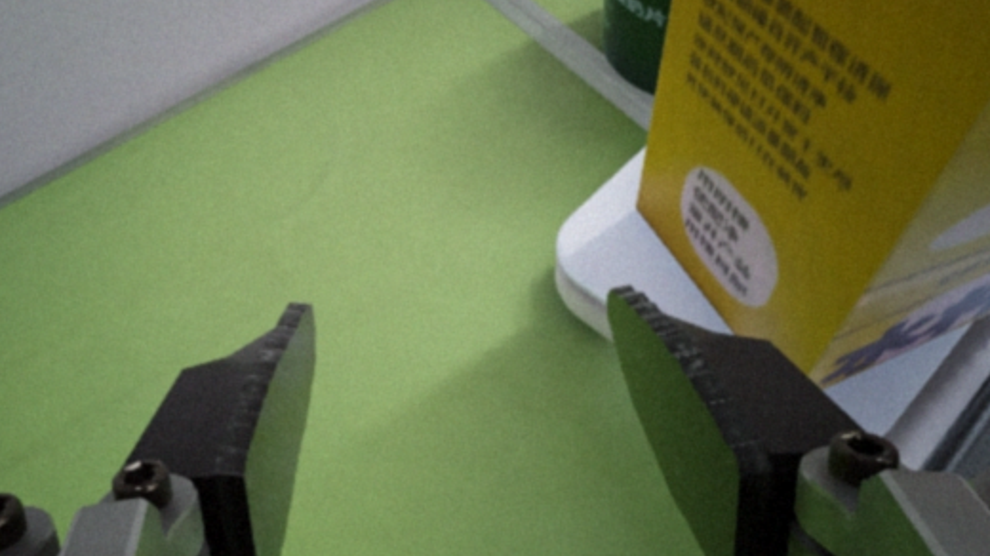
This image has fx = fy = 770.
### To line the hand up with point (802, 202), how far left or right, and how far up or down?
98 millimetres to the right, 3 millimetres up.

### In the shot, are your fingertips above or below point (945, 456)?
Above.

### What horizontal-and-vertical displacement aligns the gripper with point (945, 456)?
167 millimetres to the right, 86 millimetres down.

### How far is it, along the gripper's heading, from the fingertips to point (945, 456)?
~95 millimetres.

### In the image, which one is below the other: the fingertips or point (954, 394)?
Point (954, 394).

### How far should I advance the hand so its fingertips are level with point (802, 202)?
~77 millimetres.

